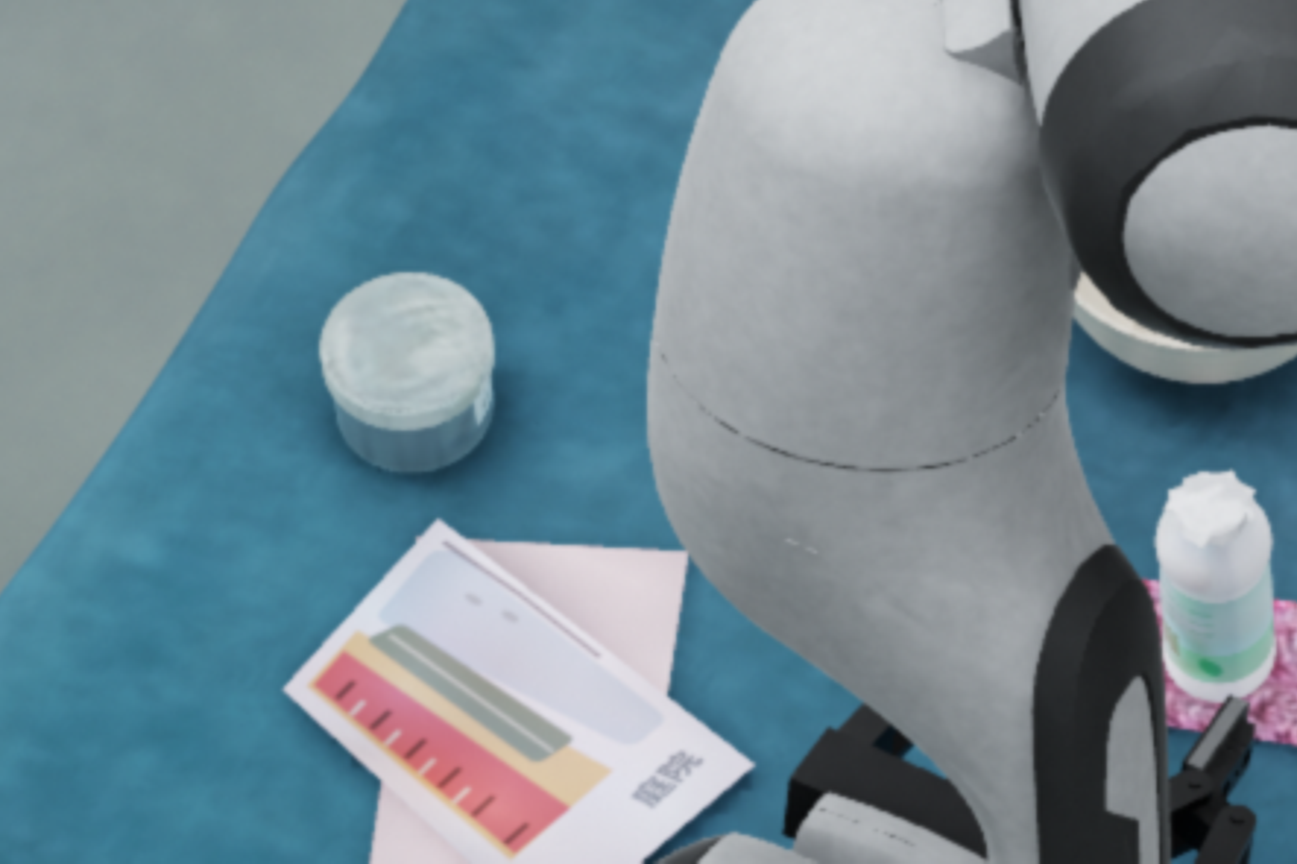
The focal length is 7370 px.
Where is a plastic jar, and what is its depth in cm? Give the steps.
Location: (443, 440)
Opposite edges: (345, 440), (491, 418)
Size in the image = sqrt((491 - 345)^2 + (440 - 418)^2) = 148 px
True size: about 5.0 cm
Distance from the camera = focal length * true size / size in the image = 7370 * 5.0 / 148 = 249.0 cm
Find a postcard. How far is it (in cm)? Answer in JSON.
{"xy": [516, 783], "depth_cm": 243.3}
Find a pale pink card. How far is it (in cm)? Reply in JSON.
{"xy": [645, 634], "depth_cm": 246.9}
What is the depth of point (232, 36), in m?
3.524
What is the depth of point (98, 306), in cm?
343.4
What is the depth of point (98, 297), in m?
3.437
